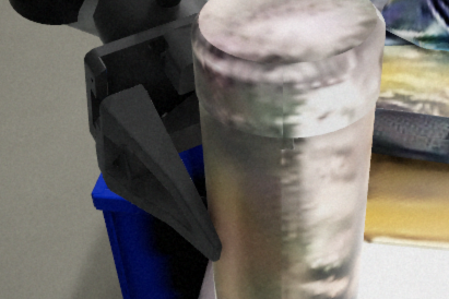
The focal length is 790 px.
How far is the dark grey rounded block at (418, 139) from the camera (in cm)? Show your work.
Physical size ~ 3.1 cm
Opposite edges: (416, 159), (423, 113)
Size in the image = sqrt((423 - 416)**2 + (159 - 113)**2) = 47 px
Distance = focal length * physical size / size in the image = 790 * 3.1 / 47 = 52.1 cm
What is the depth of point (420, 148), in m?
0.527
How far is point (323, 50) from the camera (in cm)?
25.8
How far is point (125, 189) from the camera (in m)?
0.375
